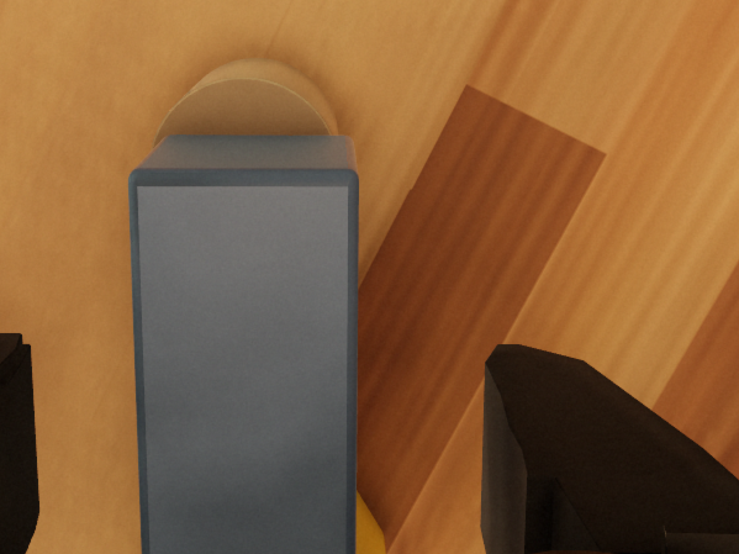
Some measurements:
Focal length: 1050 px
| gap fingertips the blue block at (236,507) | 15 millimeters |
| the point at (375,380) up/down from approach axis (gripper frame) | Down 20 millimeters |
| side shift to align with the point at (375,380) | Right 16 millimeters |
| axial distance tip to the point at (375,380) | 63 millimeters |
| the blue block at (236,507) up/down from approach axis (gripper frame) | Down 13 millimeters |
